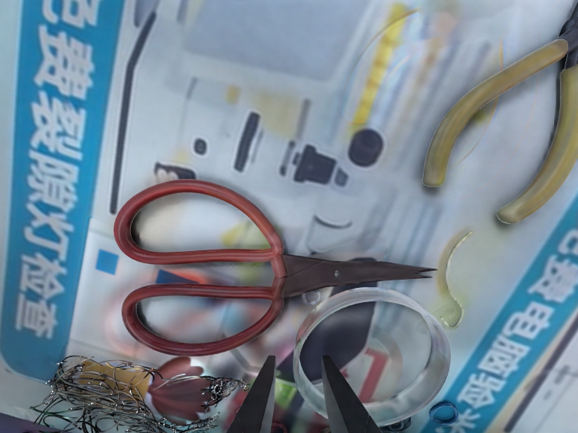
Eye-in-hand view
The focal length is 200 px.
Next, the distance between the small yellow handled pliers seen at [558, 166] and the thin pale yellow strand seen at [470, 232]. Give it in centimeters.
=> 4.4
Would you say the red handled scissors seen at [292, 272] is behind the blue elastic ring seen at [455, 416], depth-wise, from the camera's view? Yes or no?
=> No
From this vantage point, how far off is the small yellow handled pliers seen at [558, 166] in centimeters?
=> 9.0
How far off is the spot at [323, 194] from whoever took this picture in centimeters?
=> 10.0
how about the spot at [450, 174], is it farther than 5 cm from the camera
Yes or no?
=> Yes
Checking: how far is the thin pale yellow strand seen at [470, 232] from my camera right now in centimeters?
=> 10.2
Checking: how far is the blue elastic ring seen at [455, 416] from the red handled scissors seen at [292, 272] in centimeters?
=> 14.7
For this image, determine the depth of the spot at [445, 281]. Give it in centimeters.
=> 11.0
